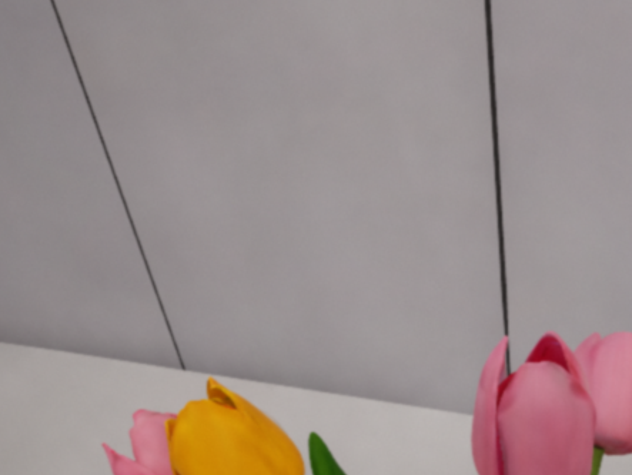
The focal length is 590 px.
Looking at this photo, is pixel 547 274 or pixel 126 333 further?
pixel 126 333

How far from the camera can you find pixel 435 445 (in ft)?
1.855

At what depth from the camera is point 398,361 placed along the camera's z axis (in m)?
0.618

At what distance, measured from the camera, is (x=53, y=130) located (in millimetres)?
665

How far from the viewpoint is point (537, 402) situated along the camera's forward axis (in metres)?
0.134

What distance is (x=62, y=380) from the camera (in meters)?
0.801

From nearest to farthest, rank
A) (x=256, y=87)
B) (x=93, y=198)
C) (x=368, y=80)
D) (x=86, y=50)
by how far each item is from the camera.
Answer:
(x=368, y=80) < (x=256, y=87) < (x=86, y=50) < (x=93, y=198)

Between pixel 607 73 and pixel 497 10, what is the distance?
93 mm

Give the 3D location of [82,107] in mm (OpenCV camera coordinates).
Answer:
(-232, -132, 632)

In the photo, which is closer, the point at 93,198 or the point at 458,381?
the point at 458,381

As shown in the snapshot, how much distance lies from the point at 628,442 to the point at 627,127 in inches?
11.49

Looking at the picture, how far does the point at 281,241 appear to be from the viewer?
606 mm

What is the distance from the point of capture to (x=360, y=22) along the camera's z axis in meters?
0.464

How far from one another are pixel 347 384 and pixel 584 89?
0.410 metres

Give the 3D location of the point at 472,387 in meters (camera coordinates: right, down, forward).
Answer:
(0.163, 0.155, 0.593)

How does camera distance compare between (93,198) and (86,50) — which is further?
(93,198)

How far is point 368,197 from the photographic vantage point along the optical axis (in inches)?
21.18

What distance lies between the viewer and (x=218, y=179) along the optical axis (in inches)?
23.68

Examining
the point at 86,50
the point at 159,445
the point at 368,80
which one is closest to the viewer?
the point at 159,445

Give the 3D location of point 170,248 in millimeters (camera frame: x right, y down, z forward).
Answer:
(-156, 12, 678)

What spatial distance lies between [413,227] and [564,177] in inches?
5.68

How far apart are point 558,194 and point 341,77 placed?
0.674 feet

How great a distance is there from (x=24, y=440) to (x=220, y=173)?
0.382m
